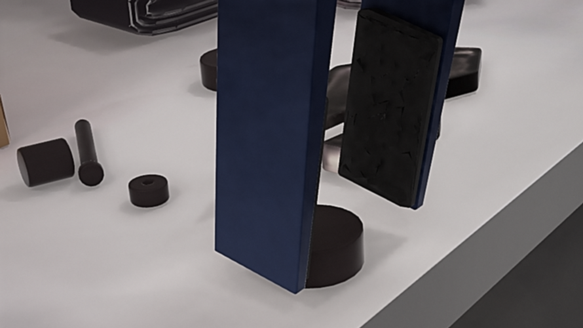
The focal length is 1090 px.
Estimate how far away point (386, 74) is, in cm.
28.6
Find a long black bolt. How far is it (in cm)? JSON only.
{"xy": [85, 144], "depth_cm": 35.6}
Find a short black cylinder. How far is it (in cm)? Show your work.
Location: (152, 194)
Opposite edges: (129, 193), (168, 188)
Apparent size = sqrt((168 - 129)^2 + (193 - 188)^2) = 39 px
Actual size: about 1.2 cm
Distance from the camera = focal length * actual size / apparent size = 1090 * 1.2 / 39 = 33.5 cm
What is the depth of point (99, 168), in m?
0.340
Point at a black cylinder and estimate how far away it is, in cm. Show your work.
Location: (59, 166)
Opposite edges: (19, 169), (72, 155)
Apparent size = sqrt((72 - 19)^2 + (169 - 155)^2) = 55 px
Actual size: about 1.8 cm
Distance from the camera = focal length * actual size / apparent size = 1090 * 1.8 / 55 = 35.7 cm
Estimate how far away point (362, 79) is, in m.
0.291
